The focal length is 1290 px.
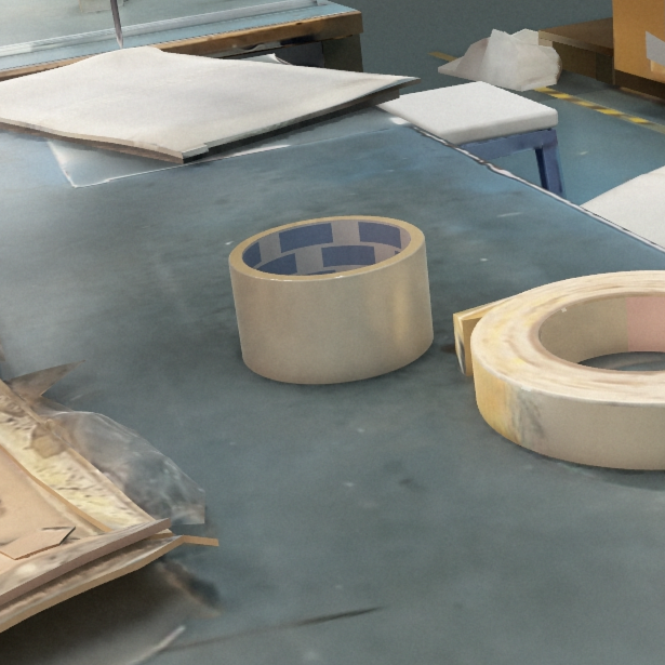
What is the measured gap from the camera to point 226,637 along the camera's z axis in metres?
0.383

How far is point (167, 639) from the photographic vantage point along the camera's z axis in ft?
1.264

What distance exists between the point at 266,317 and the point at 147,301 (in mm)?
143

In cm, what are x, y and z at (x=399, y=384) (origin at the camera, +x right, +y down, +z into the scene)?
(2.8, 2.2, 53.6)

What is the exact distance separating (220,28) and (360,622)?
1.233 metres

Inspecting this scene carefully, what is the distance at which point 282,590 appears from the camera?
403 millimetres

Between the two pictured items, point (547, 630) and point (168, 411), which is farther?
point (168, 411)

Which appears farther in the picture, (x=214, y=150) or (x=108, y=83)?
(x=108, y=83)

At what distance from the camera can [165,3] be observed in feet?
5.908

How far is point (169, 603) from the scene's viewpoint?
0.403m

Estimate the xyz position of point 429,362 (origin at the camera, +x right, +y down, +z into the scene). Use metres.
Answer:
(0.042, 0.013, 0.553)

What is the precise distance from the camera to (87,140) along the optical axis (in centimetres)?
101.7

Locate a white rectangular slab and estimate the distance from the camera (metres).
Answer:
[182,110], 1.011 metres

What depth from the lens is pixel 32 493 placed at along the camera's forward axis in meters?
0.461

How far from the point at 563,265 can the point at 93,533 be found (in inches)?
12.28

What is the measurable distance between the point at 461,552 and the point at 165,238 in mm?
400

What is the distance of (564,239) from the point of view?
0.683m

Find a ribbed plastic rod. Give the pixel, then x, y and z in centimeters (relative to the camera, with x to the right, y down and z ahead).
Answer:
[218,16], at (-13.8, -38.5, 156.9)

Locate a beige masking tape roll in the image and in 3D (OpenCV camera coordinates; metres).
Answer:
(519, 341), at (0.072, 0.003, 0.497)

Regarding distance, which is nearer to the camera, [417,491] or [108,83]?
[417,491]
